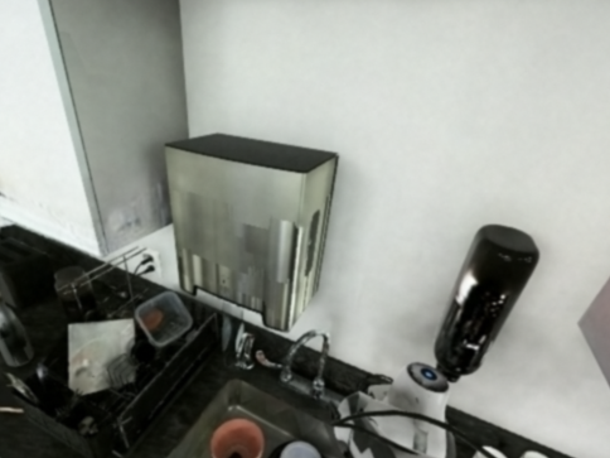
object width the clear plastic container at <158, 326> (millimeters):
146
estimated depth of the black dish rack at <153, 386> (millimeters):
787
further back: the black toaster at <24, 263> or the pink bowl at <222, 435>:
black toaster
viewer distance to the clear plastic container at <158, 326> (millimeters):
1023
